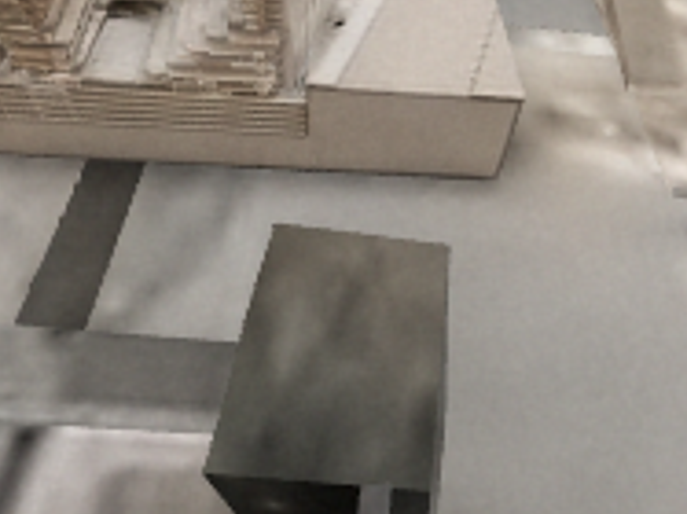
Question: In the actual world, the surface at 376,170 is how far from the surface at 75,163, in centimeters?
Answer: I'd say 24.2 centimeters.

Question: What's the depth of the surface at 12,185 in this frame, in centimeters?
Answer: Maybe 53.0 centimeters.

Question: Where along the depth axis is the surface at 145,486, counting from the camera, in centimeters?
Answer: Roughly 38.1 centimeters from the viewpoint.

Question: What's the camera depth reading for the surface at 156,457, in centimeters?
Answer: That's 39.1 centimeters.

Question: Using depth, how far is the surface at 156,457 from the surface at 12,185, in centimeters?
Answer: ~26.3 centimeters

